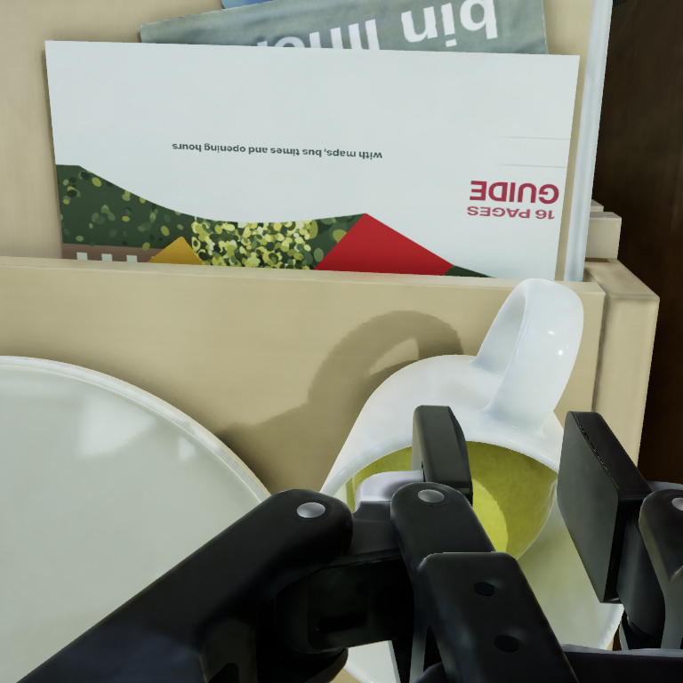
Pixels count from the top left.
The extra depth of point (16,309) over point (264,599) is 23 centimetres.
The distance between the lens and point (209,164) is 33 centimetres.
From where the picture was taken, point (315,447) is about 33 centimetres away.
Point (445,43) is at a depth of 31 centimetres.
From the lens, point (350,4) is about 31 centimetres away.
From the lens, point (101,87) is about 33 centimetres away.
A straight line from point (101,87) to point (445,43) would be 14 centimetres long.
